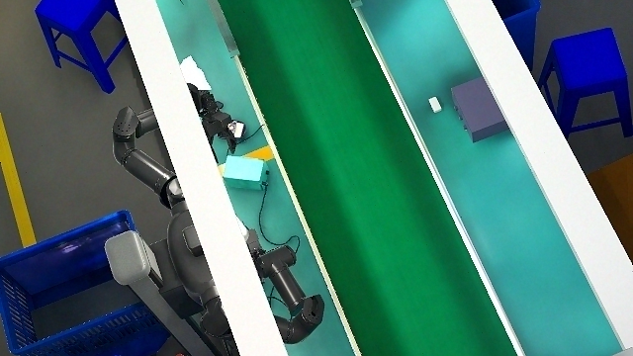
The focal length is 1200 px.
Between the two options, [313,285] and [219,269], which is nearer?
[219,269]

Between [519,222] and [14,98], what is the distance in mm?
2683

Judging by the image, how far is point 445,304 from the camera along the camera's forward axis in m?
4.349

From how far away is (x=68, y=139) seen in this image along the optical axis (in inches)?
224.21

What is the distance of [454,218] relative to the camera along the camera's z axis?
14.668 feet

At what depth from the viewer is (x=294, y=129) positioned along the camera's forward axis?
15.555 ft

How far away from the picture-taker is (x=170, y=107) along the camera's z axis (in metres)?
3.666

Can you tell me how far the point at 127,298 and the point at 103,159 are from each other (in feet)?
2.945

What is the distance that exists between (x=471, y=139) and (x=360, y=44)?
0.632 metres

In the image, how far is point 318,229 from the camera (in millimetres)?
4547

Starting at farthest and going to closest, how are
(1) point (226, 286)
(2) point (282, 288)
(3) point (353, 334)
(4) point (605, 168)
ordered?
(4) point (605, 168)
(3) point (353, 334)
(2) point (282, 288)
(1) point (226, 286)

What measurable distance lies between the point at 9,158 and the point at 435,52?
7.139 feet

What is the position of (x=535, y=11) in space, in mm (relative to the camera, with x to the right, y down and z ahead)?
(902, -686, 4957)

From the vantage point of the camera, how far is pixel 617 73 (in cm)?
487.5

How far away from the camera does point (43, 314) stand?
16.402ft

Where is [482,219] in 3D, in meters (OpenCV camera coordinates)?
(0.613, 0.152, 4.456)

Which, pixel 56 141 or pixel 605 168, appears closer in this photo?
pixel 605 168
